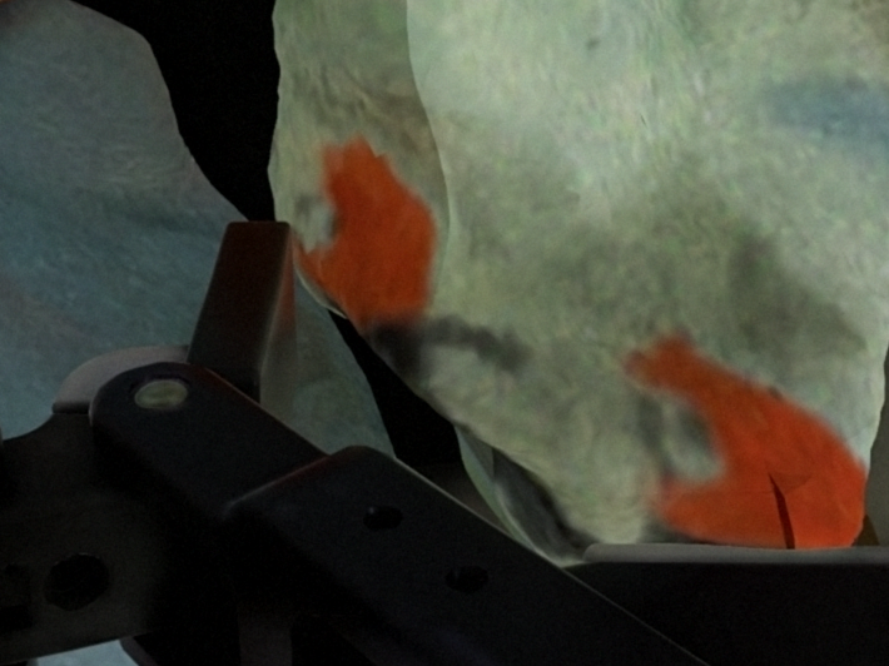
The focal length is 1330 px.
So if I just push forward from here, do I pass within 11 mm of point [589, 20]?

Nope

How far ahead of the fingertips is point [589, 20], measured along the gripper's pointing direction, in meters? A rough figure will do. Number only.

0.01

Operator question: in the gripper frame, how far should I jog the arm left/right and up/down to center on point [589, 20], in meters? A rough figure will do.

0.01 left, 0.03 up

